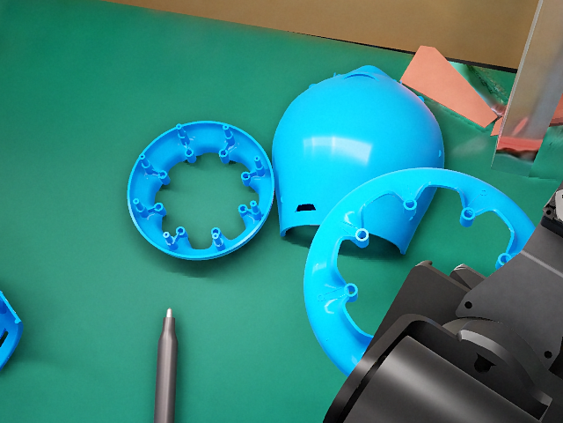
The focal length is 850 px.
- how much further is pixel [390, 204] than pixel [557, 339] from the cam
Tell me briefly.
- About 237 mm further away.
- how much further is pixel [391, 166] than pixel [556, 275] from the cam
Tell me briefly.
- About 240 mm further away.
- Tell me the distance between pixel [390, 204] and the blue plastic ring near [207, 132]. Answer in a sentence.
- The distance is about 159 mm.
